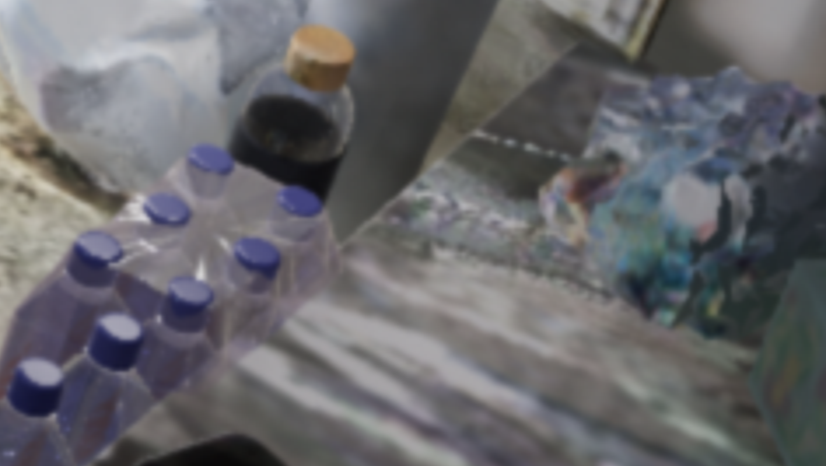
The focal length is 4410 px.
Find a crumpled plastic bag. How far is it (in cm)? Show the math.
Pixel: (722, 180)
Edge pixels: (612, 287), (808, 91)
Size in the image = √((808 - 612)² + (287 - 91)²) = 277 px
True size ≈ 18.1 cm
Distance from the camera = focal length × true size / size in the image = 4410 × 18.1 / 277 = 288.2 cm
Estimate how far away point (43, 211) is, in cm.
300.2
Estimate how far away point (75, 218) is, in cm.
300.7
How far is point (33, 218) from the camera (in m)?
2.992
